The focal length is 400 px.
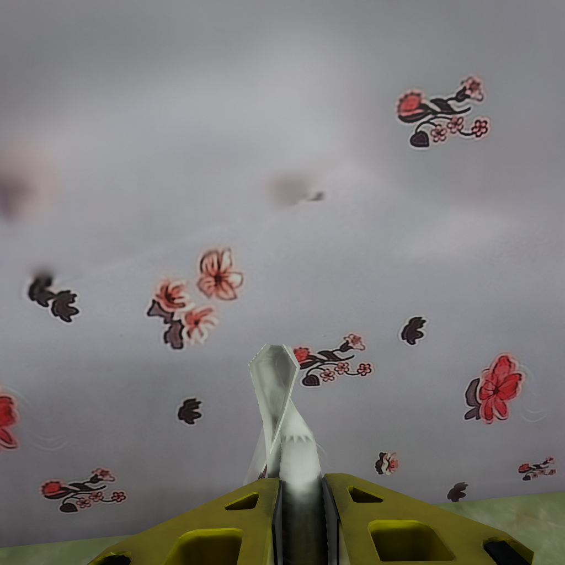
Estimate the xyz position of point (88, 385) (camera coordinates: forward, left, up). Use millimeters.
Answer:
(529, 260, -138)

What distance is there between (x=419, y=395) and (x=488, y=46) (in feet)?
1.508

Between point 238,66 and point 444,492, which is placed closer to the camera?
point 238,66

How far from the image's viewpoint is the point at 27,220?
1.495 feet

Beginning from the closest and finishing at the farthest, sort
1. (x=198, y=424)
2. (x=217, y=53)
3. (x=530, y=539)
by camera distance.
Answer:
(x=217, y=53), (x=198, y=424), (x=530, y=539)

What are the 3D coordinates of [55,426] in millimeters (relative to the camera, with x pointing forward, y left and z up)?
(543, 311, -198)

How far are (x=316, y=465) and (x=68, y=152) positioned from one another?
46.6 centimetres

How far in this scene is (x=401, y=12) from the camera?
0.428 meters

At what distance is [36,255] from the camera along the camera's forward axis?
46.9cm

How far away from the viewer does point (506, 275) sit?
542 mm

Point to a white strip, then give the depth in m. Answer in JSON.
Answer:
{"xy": [294, 449], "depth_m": 0.087}

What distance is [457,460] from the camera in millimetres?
638

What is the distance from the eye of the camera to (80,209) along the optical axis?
1.502 ft

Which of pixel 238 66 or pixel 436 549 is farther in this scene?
pixel 238 66

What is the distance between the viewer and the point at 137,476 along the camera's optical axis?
583 millimetres

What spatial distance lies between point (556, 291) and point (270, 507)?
624 millimetres

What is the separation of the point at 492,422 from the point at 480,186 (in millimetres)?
371

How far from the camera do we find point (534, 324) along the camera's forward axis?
572mm
